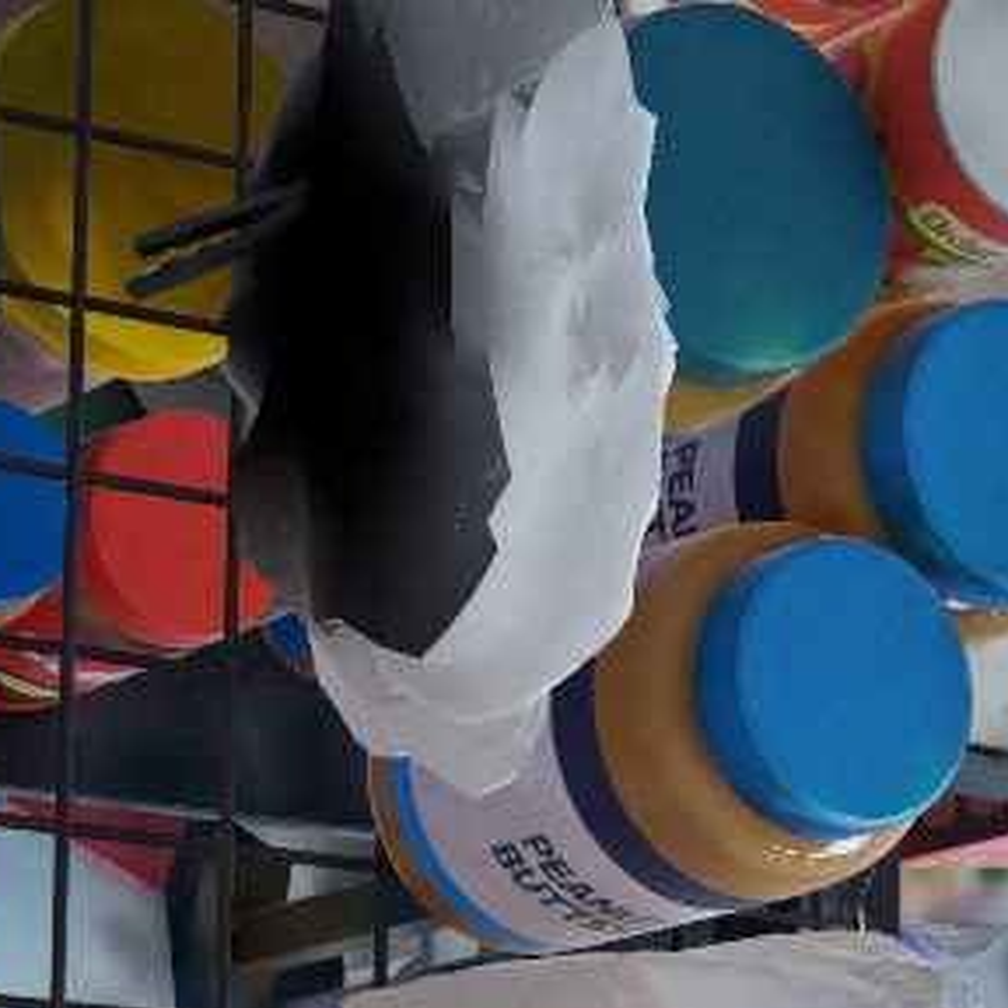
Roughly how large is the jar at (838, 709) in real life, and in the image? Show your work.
Real size ≈ 8.5 cm
Endpoints: (797, 546), (869, 832)
Apparent size = √((869 − 797)² + (832 − 546)²) = 295 px
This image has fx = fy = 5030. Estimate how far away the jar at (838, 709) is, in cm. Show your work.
Distance = focal length × real size / apparent size = 5030 × 8.5 / 295 = 144.9 cm
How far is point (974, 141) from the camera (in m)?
1.467
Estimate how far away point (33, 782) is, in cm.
229.5
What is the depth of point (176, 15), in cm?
210.8
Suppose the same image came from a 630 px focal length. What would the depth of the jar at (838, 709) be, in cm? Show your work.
Distance = focal length × real size / apparent size = 630 × 8.5 / 295 = 18.2 cm
